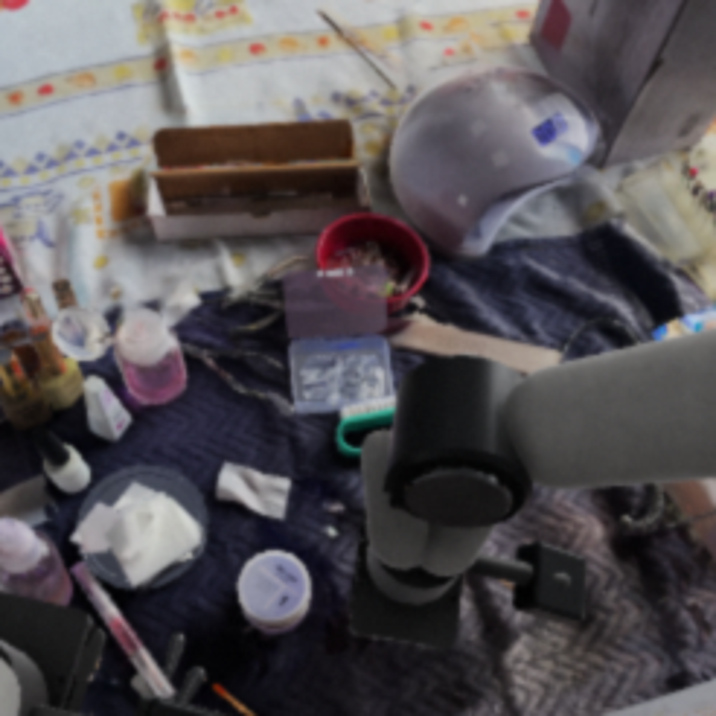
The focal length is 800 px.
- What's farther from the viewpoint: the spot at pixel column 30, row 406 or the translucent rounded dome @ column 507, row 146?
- The translucent rounded dome @ column 507, row 146, by depth.
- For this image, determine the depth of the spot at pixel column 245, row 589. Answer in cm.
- Roughly 54.7 centimetres from the viewpoint.
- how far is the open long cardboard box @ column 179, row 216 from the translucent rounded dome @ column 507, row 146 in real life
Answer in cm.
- roughly 29.4 centimetres
